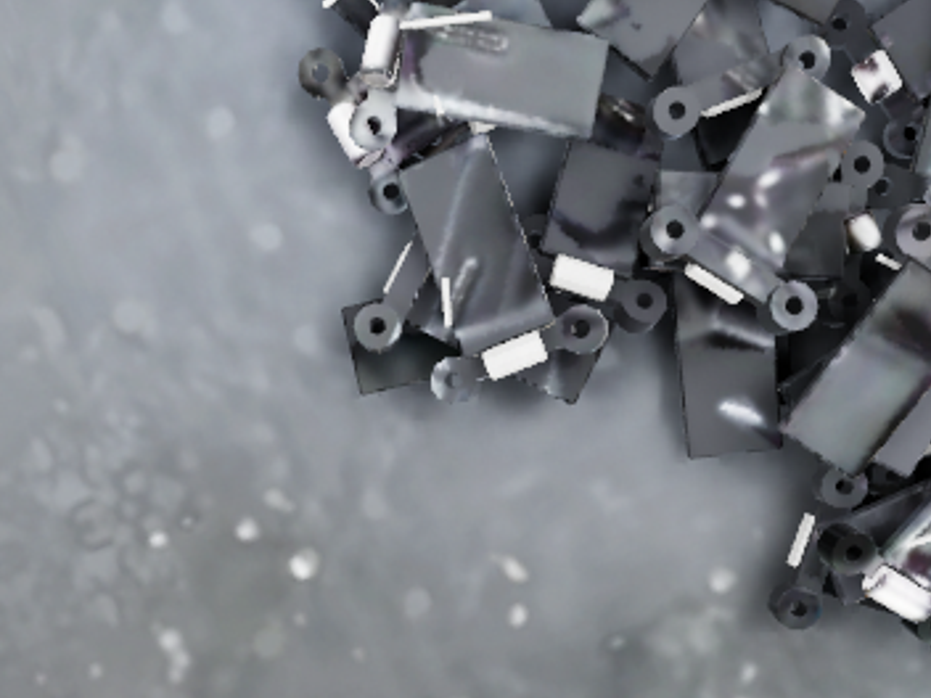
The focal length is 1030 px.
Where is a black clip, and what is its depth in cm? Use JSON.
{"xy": [405, 35], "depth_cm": 17.4}
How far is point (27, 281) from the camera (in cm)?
19.7
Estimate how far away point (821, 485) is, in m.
0.189
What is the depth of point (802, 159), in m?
0.177
